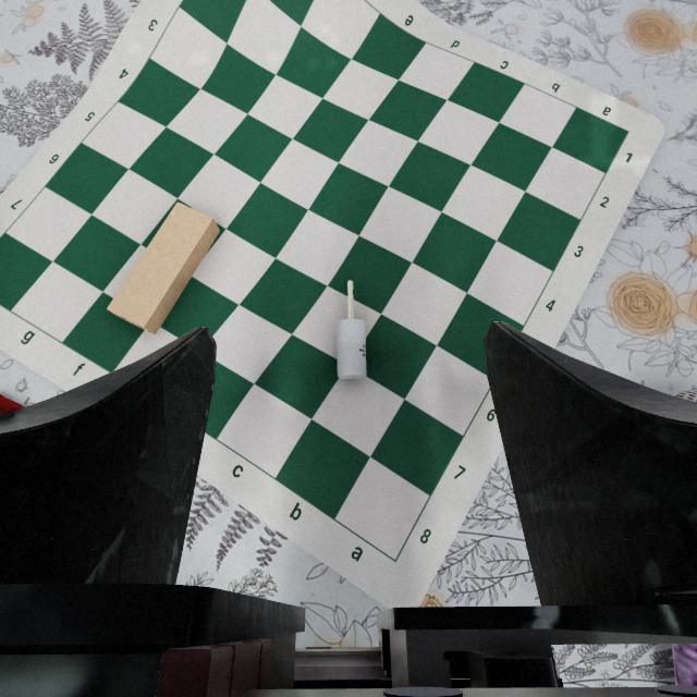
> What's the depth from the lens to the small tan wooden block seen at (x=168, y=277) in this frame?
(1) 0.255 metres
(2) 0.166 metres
1
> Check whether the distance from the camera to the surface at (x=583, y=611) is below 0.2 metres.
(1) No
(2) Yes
2
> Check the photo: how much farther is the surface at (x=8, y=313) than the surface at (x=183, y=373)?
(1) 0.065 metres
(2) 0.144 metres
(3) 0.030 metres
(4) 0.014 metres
2
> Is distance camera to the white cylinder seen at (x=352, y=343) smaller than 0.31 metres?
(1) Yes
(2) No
1
